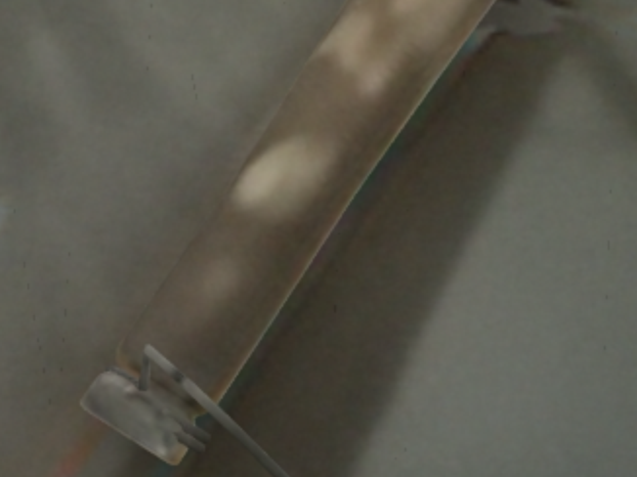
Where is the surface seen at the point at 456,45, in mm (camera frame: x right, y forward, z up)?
(20, 472, 28)

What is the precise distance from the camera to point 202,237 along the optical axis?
0.465m

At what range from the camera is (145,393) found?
0.461 m

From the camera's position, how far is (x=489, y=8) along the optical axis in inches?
18.73

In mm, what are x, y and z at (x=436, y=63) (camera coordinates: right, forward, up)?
(17, 469, 25)

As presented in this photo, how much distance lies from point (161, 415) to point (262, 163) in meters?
0.039

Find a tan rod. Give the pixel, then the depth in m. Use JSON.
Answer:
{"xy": [374, 92], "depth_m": 0.465}

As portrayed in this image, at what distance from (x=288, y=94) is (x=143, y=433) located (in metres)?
0.053

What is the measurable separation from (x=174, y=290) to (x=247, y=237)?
13 millimetres

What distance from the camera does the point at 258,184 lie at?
46.4 centimetres

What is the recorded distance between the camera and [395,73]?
0.466m

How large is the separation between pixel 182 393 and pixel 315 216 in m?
0.032

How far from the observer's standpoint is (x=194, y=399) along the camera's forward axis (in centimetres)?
46.2

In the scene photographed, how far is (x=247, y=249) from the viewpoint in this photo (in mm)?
462

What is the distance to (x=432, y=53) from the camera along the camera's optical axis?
18.42 inches
